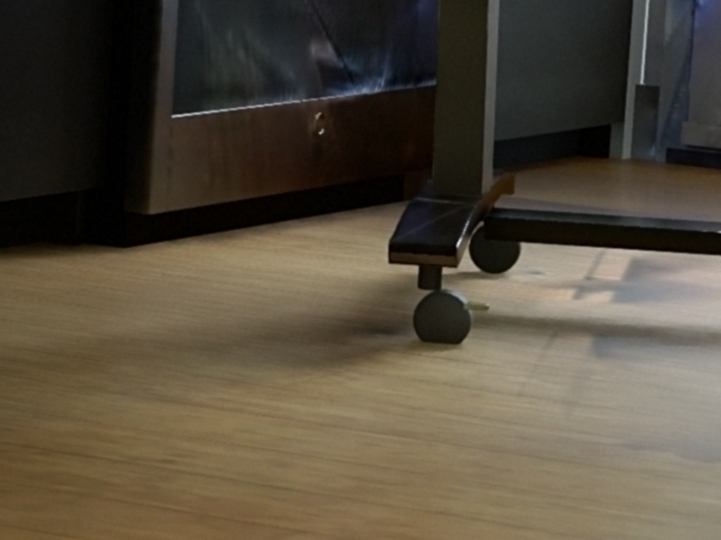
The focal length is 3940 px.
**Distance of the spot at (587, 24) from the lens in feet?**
18.2

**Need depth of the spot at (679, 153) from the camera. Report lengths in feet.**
18.6

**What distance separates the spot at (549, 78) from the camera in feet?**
17.9

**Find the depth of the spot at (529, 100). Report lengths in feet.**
17.7

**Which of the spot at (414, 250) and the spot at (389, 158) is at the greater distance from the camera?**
spot at (389, 158)

